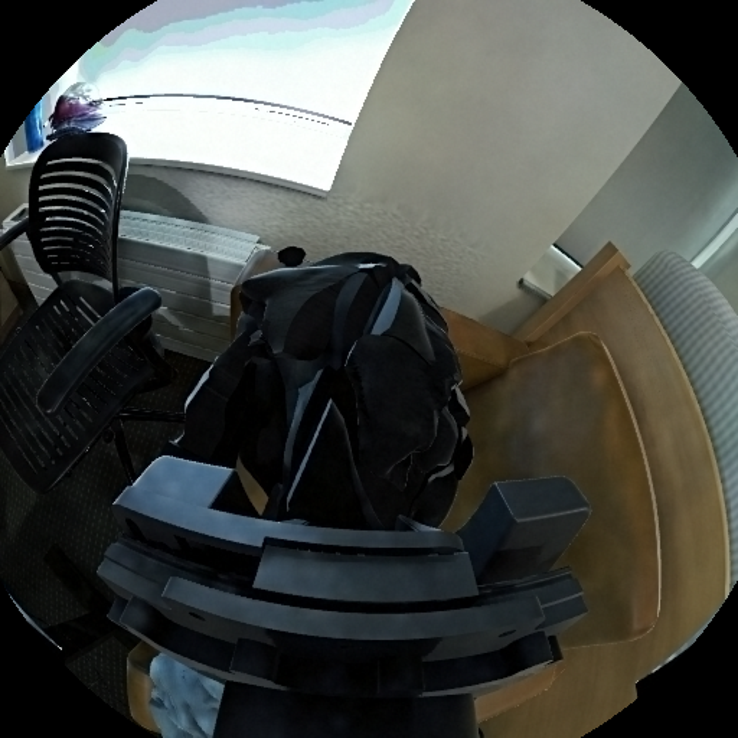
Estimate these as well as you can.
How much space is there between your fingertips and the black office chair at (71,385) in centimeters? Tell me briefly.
Something like 37.7 cm.
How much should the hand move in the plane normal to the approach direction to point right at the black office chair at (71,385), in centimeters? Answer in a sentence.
It's 36.4 cm to the left and 2.8 cm up in the gripper's frame.
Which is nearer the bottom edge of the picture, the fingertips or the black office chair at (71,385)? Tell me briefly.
The fingertips are nearer the bottom of the picture than the black office chair at (71,385).
